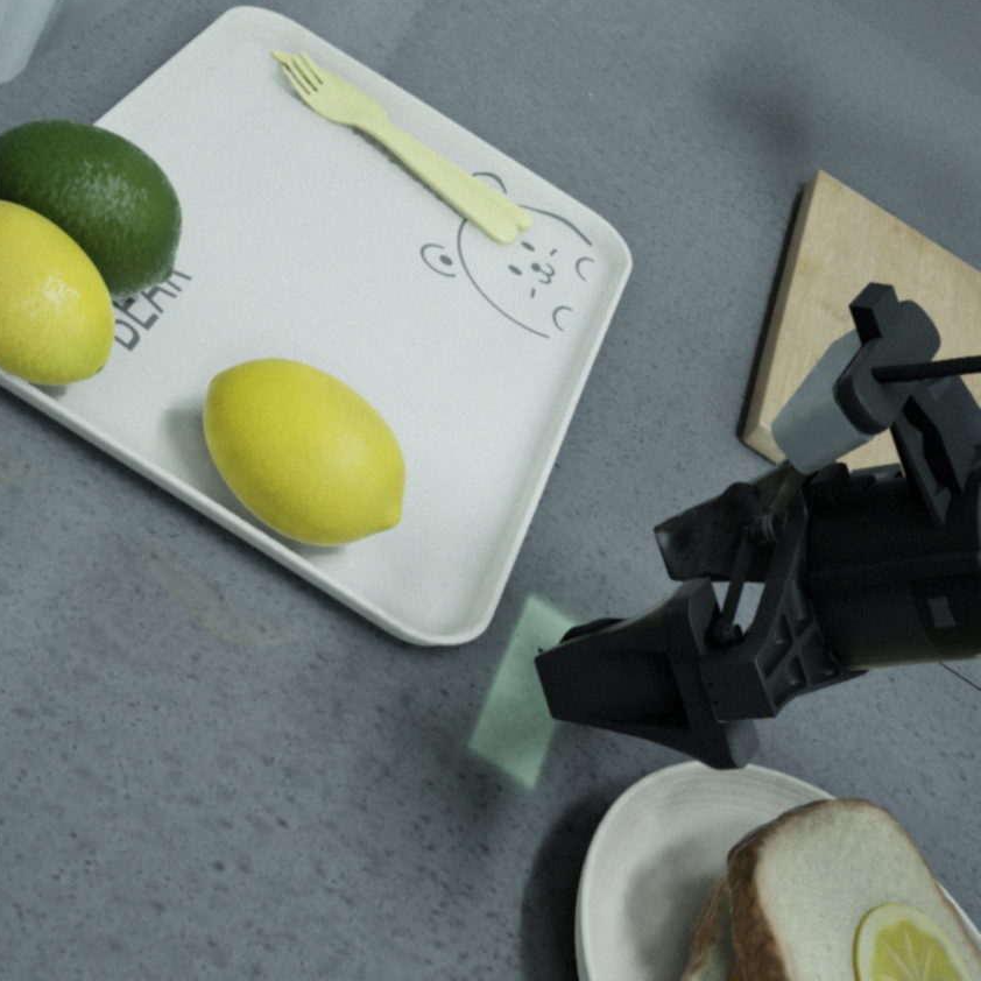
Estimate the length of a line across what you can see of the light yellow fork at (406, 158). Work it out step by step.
True size: about 15.5 cm
Endpoints: (285, 62), (512, 243)
Size in the image = sqrt((512 - 285)^2 + (243 - 62)^2) = 290 px
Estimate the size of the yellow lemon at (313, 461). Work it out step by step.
True size: about 8.8 cm
Endpoints: (222, 370), (383, 531)
Size in the image = sqrt((383 - 222)^2 + (531 - 370)^2) = 228 px
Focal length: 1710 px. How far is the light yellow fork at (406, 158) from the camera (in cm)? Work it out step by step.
Distance from the camera = focal length * true size / size in the image = 1710 * 15.5 / 290 = 91.4 cm
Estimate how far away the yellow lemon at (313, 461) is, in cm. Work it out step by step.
Distance from the camera = focal length * true size / size in the image = 1710 * 8.8 / 228 = 66.0 cm
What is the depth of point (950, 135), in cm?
134.1
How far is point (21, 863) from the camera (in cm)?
52.3
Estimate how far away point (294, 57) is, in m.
0.915
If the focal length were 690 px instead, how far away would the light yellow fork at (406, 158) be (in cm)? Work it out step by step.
Distance from the camera = focal length * true size / size in the image = 690 * 15.5 / 290 = 36.9 cm
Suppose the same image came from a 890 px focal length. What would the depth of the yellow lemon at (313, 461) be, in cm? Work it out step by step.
Distance from the camera = focal length * true size / size in the image = 890 * 8.8 / 228 = 34.4 cm
